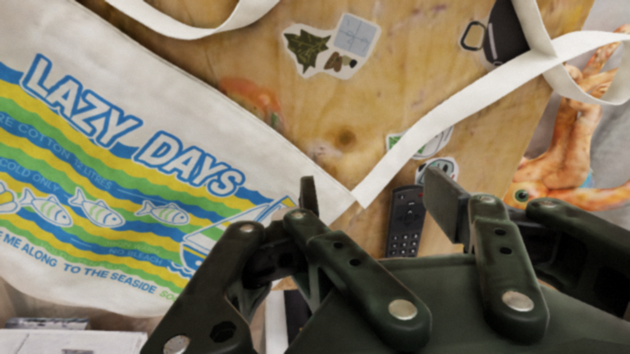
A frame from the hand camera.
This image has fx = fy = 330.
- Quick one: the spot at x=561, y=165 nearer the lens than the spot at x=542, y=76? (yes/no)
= no
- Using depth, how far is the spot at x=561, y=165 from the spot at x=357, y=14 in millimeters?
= 854
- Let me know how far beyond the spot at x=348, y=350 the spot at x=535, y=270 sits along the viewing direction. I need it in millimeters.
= 50
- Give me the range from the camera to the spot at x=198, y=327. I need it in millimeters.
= 74
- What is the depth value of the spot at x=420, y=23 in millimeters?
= 247
